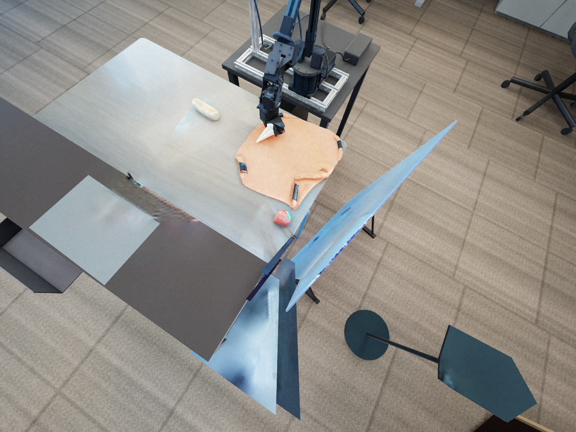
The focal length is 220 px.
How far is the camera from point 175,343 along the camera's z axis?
1.14m

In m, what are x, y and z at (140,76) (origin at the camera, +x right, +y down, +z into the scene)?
(-0.485, -0.460, 0.737)

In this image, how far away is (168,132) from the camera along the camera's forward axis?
66.8cm

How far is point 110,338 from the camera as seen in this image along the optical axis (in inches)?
44.32

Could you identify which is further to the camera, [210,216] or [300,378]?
[300,378]

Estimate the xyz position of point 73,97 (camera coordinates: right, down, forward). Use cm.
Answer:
(-66.2, -36.6, 69.1)

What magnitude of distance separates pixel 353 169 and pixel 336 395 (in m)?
1.31

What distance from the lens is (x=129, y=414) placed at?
1.03 meters

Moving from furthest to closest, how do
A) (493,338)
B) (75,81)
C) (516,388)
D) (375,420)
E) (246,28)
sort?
(246,28), (75,81), (493,338), (375,420), (516,388)

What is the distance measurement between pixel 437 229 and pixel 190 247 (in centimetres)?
152.5

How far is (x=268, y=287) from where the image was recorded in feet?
1.83

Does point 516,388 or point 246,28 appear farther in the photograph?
point 246,28

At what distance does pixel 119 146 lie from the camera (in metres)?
0.64

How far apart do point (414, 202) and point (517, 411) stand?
3.801 ft

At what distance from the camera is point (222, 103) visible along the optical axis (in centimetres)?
71.9

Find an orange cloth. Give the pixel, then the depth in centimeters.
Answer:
[312,145], 68.1 centimeters

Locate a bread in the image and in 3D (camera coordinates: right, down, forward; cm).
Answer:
[204,107], at (-24.9, -32.6, 67.2)

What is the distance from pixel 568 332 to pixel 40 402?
2741 millimetres

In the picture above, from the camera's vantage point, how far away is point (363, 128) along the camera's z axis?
1695mm
